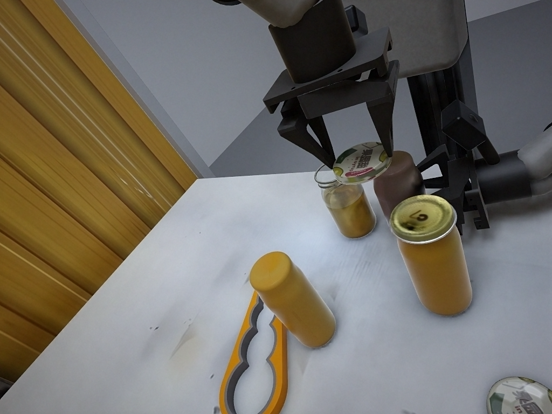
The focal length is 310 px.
1. Could you estimate how far the tall jar near (278, 282) is from the camera? Roughly is fine. Reply in plain English.
Somewhere near 13 in.
2. The small glass jar near (346, 204) or the spot at pixel (376, 140), which one's closer? Reply in plain English.
It's the small glass jar near (346, 204).
3. How distant is the spot at pixel (376, 140) from the small glass jar near (346, 204)? Roughly is fine. Reply in plain English.
About 67 in.
4. So how far away from us is the spot at pixel (323, 49) in this picture? Roughly is fine. Reply in plain English.
About 9 in from the camera.
5. Which object, the spot at pixel (163, 119) or the spot at pixel (248, 6), has more distance to the camera? Reply in plain English.
That would be the spot at pixel (163, 119).
